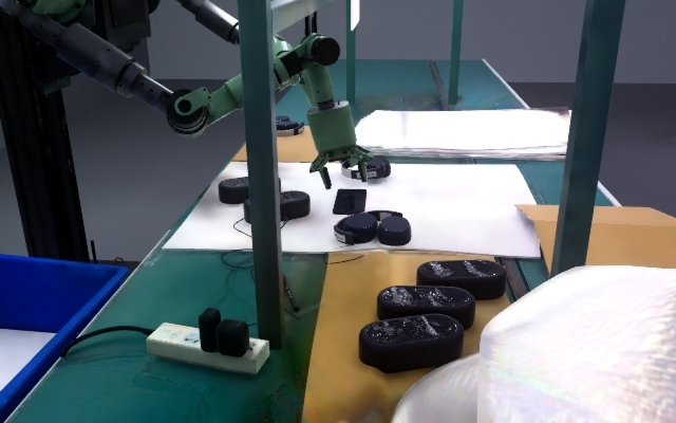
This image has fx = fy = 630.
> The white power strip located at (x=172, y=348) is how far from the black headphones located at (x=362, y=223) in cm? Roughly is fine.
The 3D distance between the black headphones located at (x=362, y=223) and the white power strip located at (x=172, y=348) comes to 56 cm.
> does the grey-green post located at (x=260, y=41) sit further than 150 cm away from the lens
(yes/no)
no
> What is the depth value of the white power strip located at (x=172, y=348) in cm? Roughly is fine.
The white power strip located at (x=172, y=348) is at a depth of 98 cm.
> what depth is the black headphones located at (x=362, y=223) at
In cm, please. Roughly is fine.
The black headphones located at (x=362, y=223) appears at a camera distance of 140 cm.
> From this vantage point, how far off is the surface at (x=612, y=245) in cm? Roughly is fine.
Relative to the camera, the surface at (x=612, y=245) sits at a depth of 131 cm.
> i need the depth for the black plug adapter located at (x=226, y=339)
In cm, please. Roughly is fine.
The black plug adapter located at (x=226, y=339) sits 92 cm from the camera.
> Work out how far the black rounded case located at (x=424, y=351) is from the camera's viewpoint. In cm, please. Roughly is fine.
From the viewpoint of this photo, the black rounded case located at (x=424, y=351) is 95 cm away.
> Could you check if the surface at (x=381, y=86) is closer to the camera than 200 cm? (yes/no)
no
